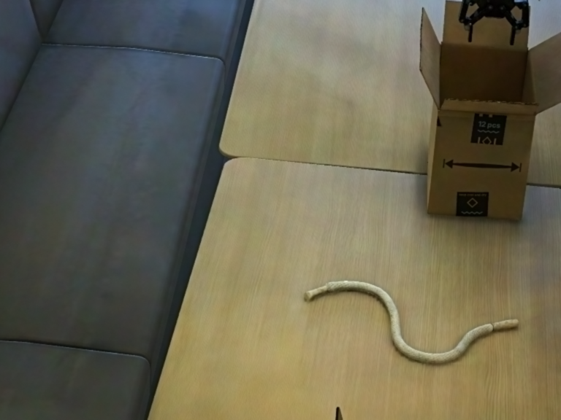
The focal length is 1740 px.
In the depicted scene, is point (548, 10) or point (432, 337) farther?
point (548, 10)

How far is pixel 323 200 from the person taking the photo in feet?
12.729

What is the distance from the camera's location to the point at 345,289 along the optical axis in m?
3.564

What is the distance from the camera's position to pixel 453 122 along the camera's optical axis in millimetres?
3721

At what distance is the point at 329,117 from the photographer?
421.9 centimetres

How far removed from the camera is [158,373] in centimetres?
457.6

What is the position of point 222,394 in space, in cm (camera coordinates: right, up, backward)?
(-10.8, -34.5, -324.0)

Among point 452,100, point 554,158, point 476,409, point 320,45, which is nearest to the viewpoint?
point 476,409

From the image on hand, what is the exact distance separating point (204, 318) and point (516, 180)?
79.3 cm

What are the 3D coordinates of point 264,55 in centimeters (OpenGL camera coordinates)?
(-4.1, 40.0, -449.4)

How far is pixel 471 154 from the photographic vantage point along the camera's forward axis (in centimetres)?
375.9

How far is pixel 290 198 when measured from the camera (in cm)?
387.8

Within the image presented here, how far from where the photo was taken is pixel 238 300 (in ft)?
11.532

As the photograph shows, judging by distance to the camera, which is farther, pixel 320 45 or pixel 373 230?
pixel 320 45

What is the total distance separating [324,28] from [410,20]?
245mm

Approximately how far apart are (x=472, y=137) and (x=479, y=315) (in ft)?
1.418

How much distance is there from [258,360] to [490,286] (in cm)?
56.3
